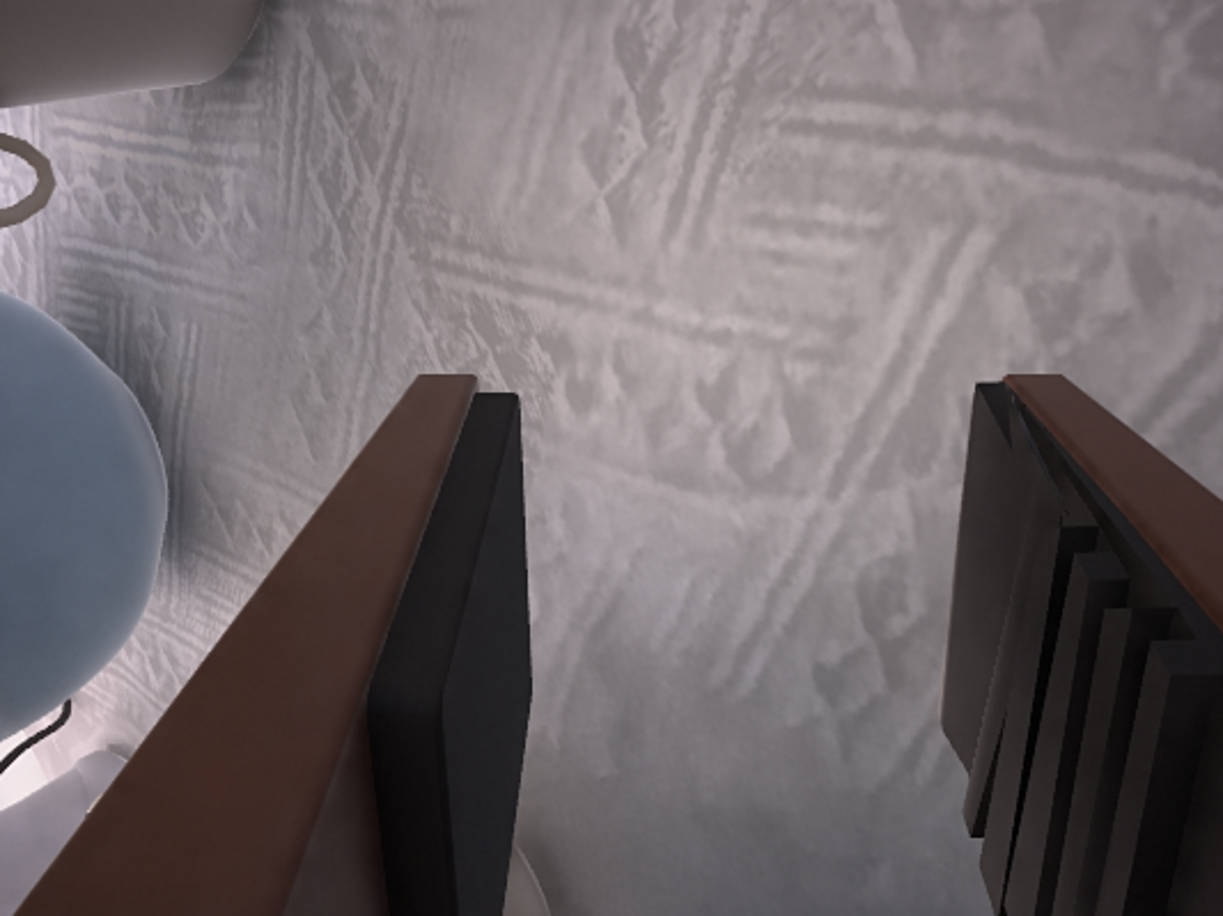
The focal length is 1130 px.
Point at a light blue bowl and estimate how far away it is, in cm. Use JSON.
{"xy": [30, 517], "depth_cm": 24.9}
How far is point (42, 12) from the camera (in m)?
0.187
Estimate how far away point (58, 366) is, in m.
0.268
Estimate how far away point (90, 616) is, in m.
0.268
